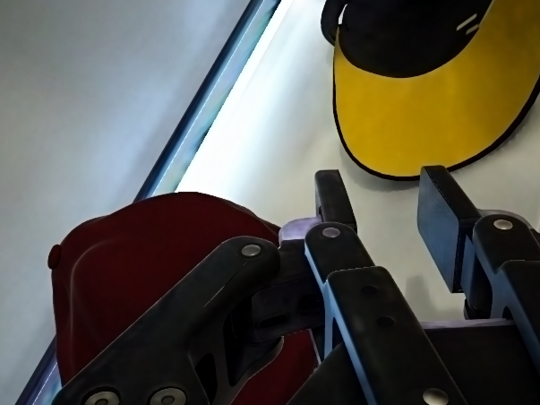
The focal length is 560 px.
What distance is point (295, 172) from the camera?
45.0 cm

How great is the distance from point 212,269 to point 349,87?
0.930 ft

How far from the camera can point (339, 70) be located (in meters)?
0.390

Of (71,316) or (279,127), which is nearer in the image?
(71,316)

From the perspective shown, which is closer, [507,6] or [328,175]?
[328,175]

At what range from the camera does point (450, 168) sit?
0.300 meters

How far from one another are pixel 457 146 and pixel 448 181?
0.157 metres

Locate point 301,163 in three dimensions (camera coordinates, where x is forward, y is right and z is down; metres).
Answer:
(0.451, 0.025, -0.031)

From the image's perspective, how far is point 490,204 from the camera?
0.882ft

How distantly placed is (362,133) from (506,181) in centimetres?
10.3

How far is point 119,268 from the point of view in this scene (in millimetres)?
273

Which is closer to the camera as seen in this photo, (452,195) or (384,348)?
(384,348)

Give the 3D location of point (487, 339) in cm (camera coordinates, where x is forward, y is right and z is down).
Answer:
(9.6, 3.8, 2.4)

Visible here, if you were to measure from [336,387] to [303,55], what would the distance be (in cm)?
53.0

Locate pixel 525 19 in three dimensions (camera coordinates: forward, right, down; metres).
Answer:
(0.270, 0.124, -0.089)

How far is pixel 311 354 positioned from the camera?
27.0cm

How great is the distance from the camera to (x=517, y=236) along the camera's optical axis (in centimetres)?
12.1

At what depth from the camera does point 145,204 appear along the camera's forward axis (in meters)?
0.309

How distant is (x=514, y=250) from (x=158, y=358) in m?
0.075

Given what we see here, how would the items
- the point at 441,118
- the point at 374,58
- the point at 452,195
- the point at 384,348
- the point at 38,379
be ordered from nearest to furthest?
the point at 384,348 → the point at 452,195 → the point at 441,118 → the point at 374,58 → the point at 38,379

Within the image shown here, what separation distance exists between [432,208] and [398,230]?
158mm

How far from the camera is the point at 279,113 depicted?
1.791ft

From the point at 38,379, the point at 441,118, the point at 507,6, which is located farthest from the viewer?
the point at 38,379
